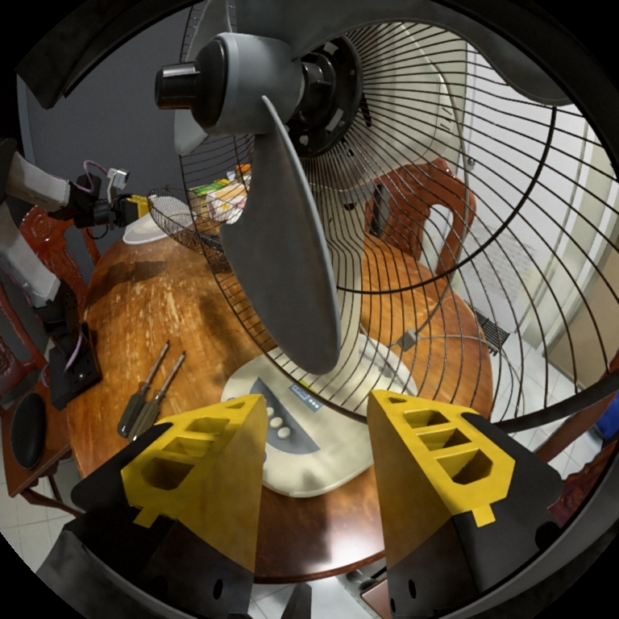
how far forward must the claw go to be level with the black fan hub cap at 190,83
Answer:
6.1 cm
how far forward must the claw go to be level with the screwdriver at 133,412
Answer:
14.6 cm
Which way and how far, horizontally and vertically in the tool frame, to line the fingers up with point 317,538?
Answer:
Right by 0.7 cm / down by 25.4 cm
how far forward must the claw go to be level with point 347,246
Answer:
16.4 cm
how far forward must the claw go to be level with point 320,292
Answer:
3.7 cm
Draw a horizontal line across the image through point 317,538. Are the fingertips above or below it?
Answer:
Above
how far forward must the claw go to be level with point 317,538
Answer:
1.8 cm
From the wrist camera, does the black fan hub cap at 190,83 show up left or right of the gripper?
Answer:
Left
